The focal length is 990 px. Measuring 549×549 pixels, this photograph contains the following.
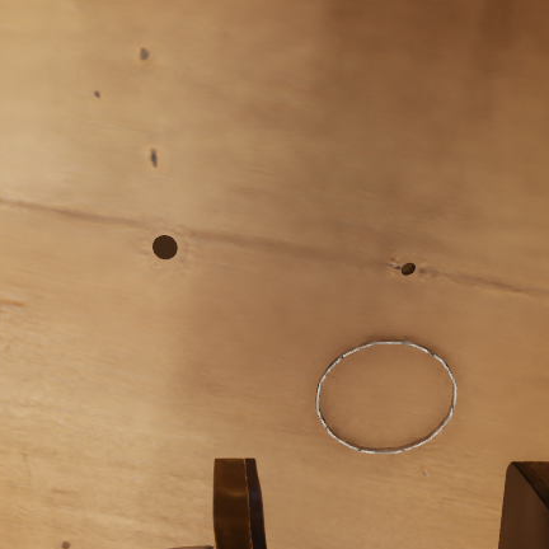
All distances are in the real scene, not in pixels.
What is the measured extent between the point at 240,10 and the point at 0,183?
0.109m

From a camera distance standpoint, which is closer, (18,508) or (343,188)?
(343,188)

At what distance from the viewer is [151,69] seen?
14.11 inches

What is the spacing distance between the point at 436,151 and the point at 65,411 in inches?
6.82

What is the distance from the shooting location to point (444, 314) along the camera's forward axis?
1.226 feet

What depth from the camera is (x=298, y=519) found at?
394mm

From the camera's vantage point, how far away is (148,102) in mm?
361

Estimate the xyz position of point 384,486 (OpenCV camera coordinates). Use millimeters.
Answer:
(43, 83, 390)

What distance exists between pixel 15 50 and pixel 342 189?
0.420 feet

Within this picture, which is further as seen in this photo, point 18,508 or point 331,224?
point 18,508

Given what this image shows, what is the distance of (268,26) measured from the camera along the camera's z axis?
1.160 feet

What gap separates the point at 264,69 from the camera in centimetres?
35.7

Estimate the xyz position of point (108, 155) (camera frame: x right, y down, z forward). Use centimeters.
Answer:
(-6.1, -4.4, 36.6)

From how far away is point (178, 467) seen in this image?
1.285 feet

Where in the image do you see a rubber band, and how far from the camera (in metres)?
(454, 388), 0.375 metres

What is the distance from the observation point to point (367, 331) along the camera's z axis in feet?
1.234

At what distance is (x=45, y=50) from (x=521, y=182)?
17.7 cm

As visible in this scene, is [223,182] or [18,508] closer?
[223,182]
